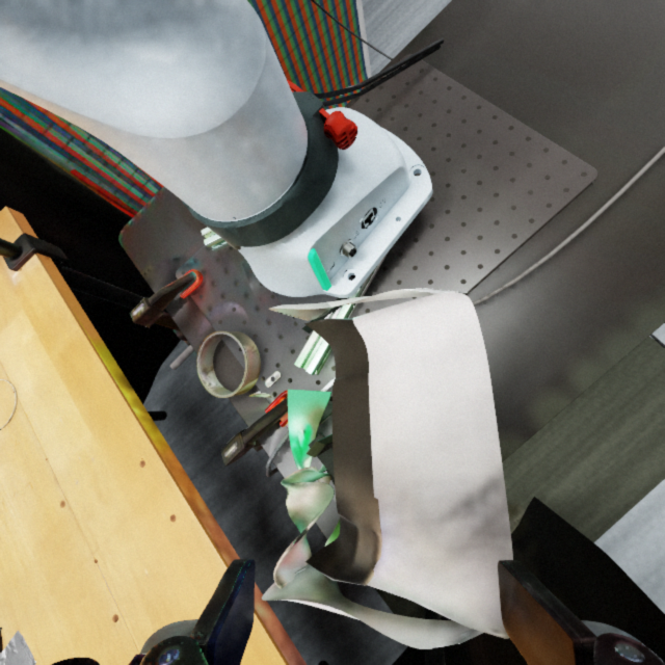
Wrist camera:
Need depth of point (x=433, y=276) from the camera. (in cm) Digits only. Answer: 38
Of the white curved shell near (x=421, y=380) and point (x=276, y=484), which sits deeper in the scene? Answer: point (x=276, y=484)
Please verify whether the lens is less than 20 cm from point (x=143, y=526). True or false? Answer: false
